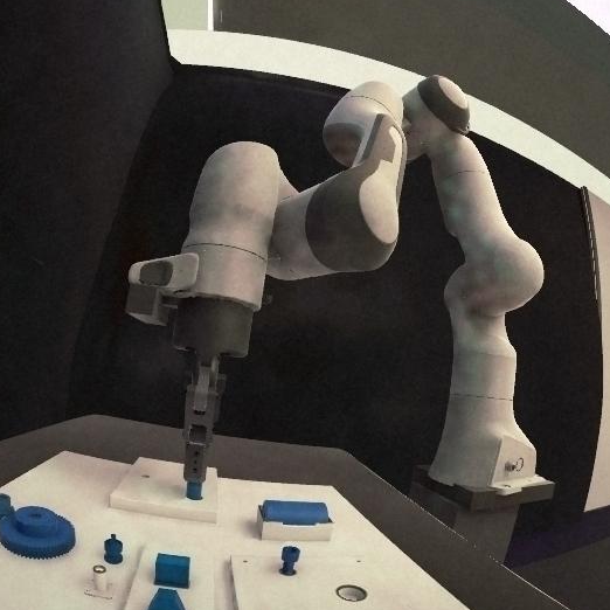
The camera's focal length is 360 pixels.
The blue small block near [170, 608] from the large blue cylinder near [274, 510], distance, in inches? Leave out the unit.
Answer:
6.3
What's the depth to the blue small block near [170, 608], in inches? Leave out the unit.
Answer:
5.0
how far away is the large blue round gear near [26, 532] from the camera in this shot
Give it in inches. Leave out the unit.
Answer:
6.0
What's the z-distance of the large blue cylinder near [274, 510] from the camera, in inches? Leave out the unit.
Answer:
11.0
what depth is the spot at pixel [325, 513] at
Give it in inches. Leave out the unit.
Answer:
11.3
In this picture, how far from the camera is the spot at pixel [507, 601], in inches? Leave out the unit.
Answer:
6.9
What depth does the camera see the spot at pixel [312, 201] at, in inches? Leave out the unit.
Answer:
12.8
